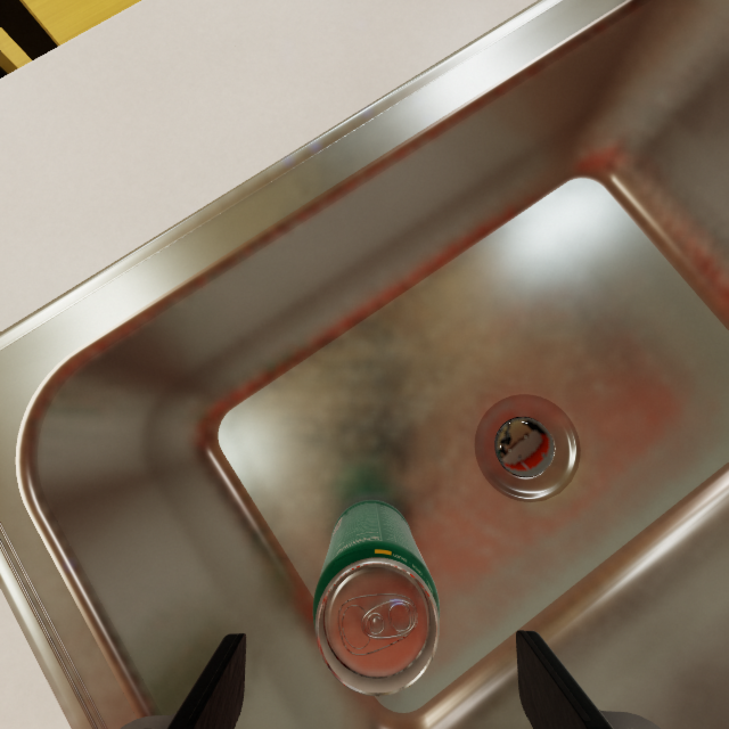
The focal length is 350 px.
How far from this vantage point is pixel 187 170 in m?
0.17

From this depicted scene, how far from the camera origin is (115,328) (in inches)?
6.00

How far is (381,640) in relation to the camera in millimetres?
142

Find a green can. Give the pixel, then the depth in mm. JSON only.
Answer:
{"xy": [375, 620], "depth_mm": 142}

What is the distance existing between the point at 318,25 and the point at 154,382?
0.684ft

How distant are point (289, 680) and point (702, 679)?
213mm

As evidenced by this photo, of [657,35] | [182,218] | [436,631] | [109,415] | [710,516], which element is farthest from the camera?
[710,516]

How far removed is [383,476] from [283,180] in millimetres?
194

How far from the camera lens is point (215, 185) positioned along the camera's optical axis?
16.5cm

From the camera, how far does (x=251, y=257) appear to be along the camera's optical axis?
16.3 centimetres

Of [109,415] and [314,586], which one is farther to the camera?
[314,586]

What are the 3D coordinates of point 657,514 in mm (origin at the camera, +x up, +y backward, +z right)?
(-105, -243, 205)

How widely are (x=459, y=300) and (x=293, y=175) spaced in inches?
6.02

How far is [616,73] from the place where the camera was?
220 millimetres

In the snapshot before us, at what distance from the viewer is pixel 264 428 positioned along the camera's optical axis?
252mm

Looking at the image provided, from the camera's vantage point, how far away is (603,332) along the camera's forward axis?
0.26 metres

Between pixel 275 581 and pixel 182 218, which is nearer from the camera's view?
pixel 182 218

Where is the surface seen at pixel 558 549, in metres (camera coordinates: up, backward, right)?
(-0.128, -0.240, 0.134)
